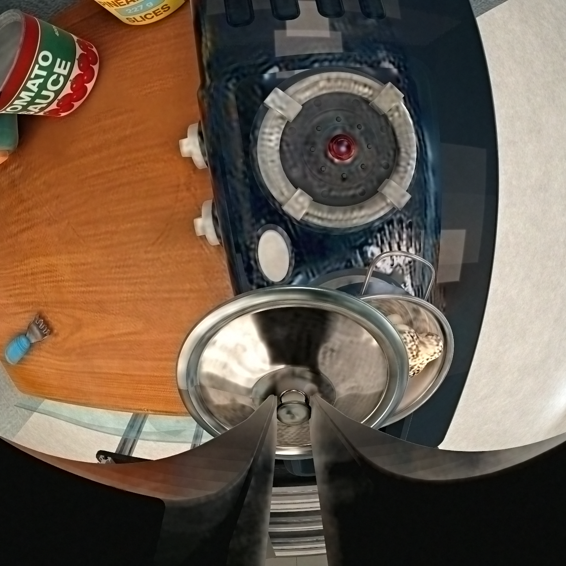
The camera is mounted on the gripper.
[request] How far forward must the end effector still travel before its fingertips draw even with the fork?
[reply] About 3.0 inches, forward only.
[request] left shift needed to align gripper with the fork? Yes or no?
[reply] yes
